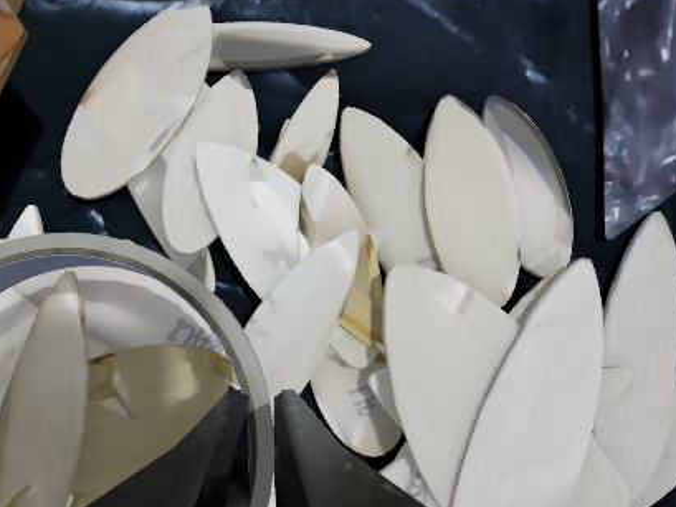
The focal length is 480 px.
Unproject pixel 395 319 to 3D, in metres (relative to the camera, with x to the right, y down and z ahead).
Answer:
(0.018, 0.022, 0.162)

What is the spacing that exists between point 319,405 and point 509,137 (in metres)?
0.126

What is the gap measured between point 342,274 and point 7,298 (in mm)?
114

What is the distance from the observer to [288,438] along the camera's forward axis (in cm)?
6.9

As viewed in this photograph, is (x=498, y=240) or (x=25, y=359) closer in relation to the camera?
(x=25, y=359)

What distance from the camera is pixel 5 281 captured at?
0.104 m

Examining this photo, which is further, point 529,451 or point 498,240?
point 498,240

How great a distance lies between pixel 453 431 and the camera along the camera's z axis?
6.32 inches

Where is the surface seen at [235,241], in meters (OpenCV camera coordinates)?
(-0.038, -0.004, 0.169)

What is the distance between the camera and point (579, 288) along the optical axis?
0.554ft

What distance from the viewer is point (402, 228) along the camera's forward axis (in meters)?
0.184

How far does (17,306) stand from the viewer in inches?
5.72

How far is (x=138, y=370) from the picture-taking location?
13.9cm

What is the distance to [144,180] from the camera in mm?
173

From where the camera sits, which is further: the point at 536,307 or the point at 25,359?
the point at 536,307

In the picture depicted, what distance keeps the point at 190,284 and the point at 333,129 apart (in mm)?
104

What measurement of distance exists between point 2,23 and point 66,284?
7.6 centimetres
